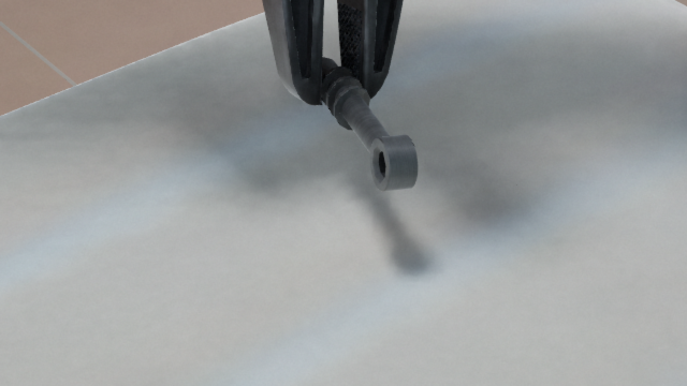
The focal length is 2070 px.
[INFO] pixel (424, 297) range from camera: 532mm
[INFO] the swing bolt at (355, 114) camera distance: 545mm
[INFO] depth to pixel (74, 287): 538mm
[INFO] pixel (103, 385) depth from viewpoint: 507mm
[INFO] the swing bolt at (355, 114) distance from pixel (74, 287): 86mm
